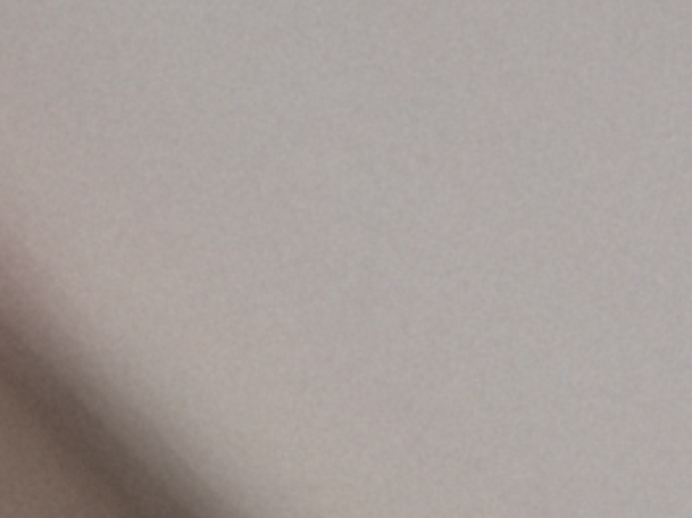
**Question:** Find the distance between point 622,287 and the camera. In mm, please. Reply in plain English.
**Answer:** The camera's distance to point 622,287 comes out to 502 millimeters.

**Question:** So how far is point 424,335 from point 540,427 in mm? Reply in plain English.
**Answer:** The vector from point 424,335 to point 540,427 has a length of 21 millimeters.

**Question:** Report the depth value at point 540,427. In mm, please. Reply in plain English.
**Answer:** From where the picture was taken, point 540,427 is about 561 millimeters away.

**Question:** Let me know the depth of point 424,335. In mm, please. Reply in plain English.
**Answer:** The camera is separated from point 424,335 by 572 millimeters.

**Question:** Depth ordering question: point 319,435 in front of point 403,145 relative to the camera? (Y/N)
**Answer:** N

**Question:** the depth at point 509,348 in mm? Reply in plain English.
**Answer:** The photo places point 509,348 at a depth of 549 millimeters.

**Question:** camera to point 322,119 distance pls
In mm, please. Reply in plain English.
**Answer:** In camera coordinates, point 322,119 has a depth of 542 millimeters.

